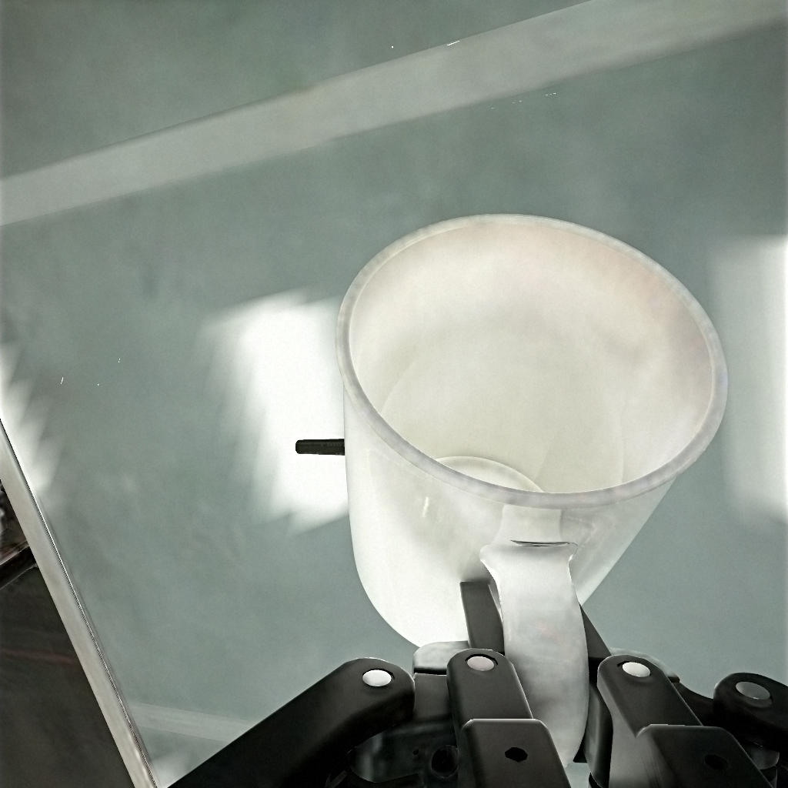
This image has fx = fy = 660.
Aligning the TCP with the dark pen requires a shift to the left.
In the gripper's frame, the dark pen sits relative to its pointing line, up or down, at 0.003 metres up.
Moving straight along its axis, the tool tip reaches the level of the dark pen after 0.189 metres.
